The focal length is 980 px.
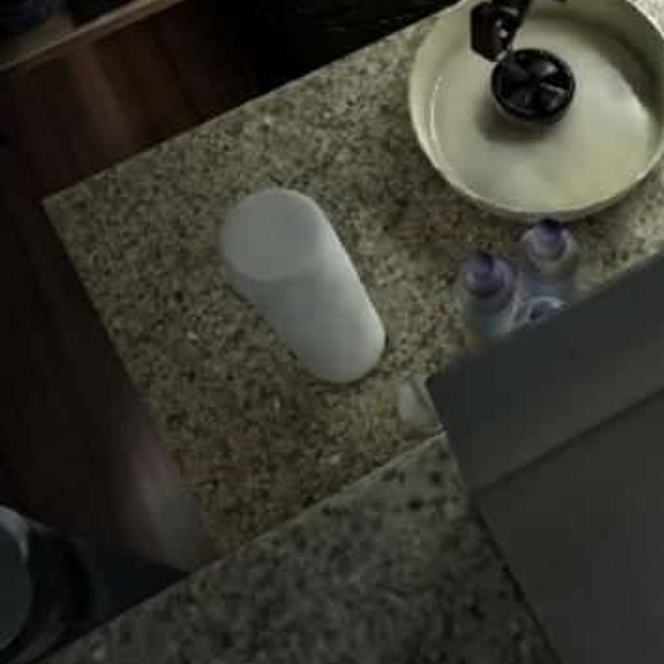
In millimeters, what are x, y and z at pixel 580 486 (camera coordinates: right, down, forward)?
(204, 127, 795)

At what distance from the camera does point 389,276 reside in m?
1.025

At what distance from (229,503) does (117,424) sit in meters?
1.038

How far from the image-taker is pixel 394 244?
1.035 m

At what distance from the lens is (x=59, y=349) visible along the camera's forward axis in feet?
6.737

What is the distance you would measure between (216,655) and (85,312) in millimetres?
1337

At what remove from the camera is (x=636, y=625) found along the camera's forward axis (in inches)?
29.71

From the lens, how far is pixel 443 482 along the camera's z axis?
2.723 feet

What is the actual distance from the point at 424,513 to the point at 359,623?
0.332 ft

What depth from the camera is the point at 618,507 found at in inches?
30.84

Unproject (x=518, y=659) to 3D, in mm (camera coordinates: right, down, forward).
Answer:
(148, 258, 777)

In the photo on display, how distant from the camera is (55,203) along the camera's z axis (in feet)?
3.715

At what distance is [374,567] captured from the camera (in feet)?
2.696
